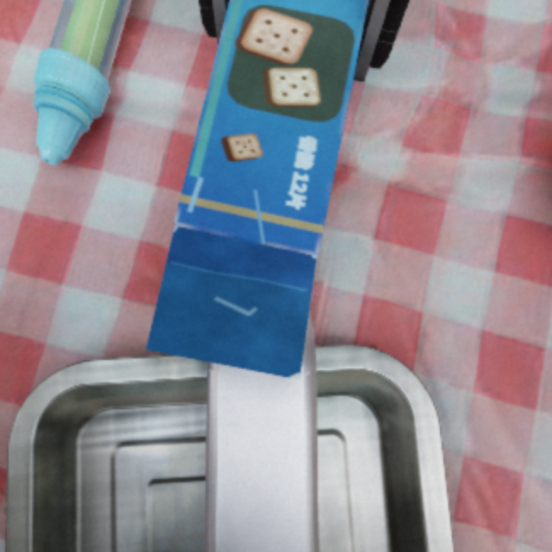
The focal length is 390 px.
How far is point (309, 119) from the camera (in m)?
0.140
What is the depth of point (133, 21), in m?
0.211
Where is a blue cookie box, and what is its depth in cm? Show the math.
Pixel: (272, 177)
Endpoints: (210, 77), (348, 104)
Span in the image = sqrt((348 - 210)^2 + (104 - 77)^2) = 141 px
Actual span ≈ 5.1 cm
Distance = focal length * actual span / span in the image = 390 * 5.1 / 141 = 14.1 cm
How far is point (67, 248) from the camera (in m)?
0.194
